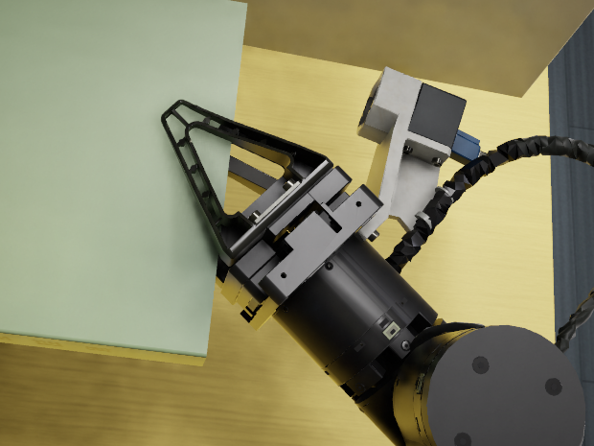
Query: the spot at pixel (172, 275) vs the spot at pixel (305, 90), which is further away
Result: spot at pixel (305, 90)
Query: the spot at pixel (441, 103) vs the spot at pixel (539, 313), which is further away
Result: spot at pixel (539, 313)
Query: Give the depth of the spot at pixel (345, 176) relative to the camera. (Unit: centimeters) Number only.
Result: 35.3
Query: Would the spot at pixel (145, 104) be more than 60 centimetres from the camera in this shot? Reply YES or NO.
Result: NO
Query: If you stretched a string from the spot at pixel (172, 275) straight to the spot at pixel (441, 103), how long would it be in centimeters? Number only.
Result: 15.7
